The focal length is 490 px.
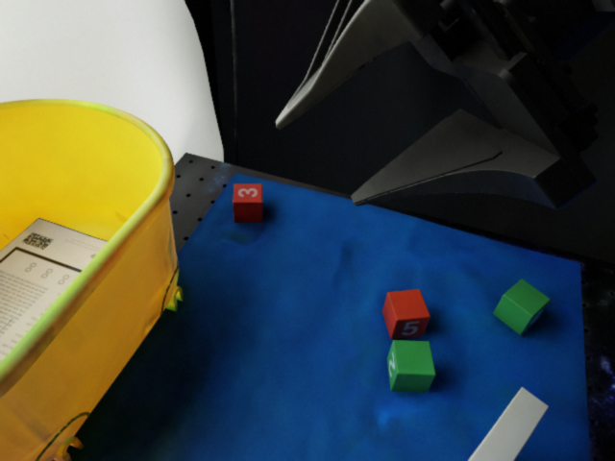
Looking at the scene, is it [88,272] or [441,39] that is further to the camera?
[88,272]

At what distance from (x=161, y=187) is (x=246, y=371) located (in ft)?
0.539

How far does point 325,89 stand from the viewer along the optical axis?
0.726 feet

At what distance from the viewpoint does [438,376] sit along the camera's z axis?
40.1cm

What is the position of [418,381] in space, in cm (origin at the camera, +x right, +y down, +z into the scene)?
(8.6, 11.7, 37.8)

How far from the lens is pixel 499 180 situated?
0.685 feet

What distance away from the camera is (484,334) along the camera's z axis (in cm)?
43.4

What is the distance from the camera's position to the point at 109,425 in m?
0.362

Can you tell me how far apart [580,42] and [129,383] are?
1.215ft

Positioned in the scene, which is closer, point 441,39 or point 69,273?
point 441,39

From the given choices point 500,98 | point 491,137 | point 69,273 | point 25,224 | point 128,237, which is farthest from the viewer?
point 25,224

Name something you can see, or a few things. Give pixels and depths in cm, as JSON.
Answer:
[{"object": "red cube", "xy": [406, 320], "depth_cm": 40.5}, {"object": "green cube", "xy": [413, 362], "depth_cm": 37.6}]

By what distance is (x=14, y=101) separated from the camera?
40.7cm

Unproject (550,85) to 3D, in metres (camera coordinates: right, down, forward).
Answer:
(0.084, -0.050, 0.169)

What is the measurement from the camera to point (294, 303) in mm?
444

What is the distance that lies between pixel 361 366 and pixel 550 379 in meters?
0.157

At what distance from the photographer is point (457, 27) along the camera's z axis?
206 mm

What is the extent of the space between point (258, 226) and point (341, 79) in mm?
316
